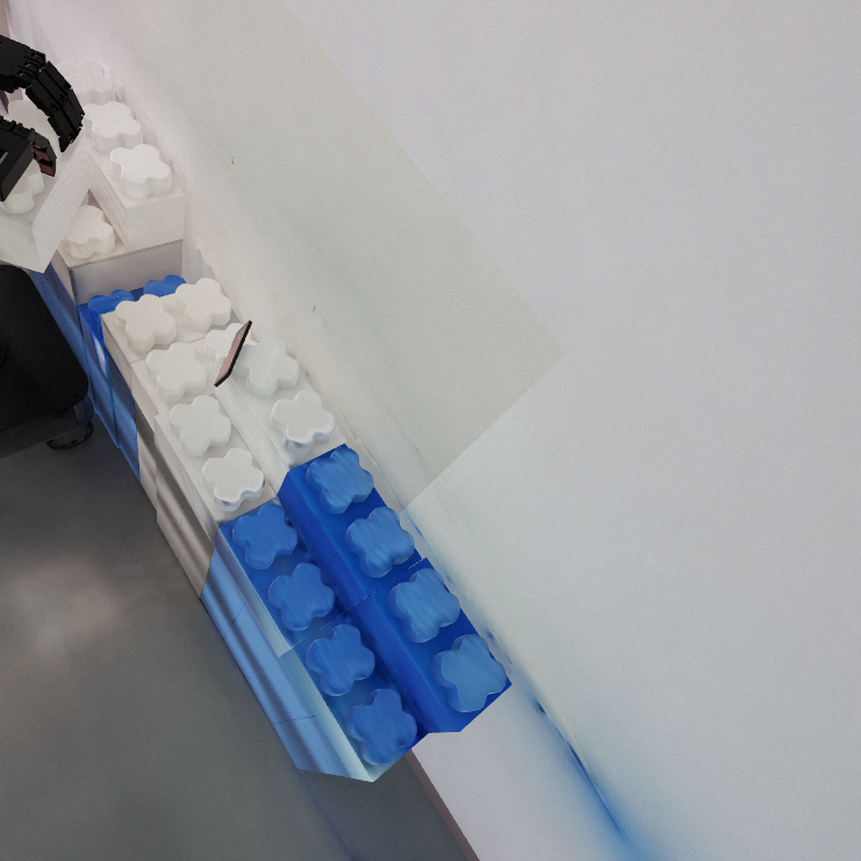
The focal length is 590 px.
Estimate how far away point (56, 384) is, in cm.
167.5
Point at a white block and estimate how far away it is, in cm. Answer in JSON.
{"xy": [192, 460], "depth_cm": 132.8}
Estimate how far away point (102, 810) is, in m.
1.61
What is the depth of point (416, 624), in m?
1.12
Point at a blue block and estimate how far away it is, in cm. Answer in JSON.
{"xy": [372, 703], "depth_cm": 117.9}
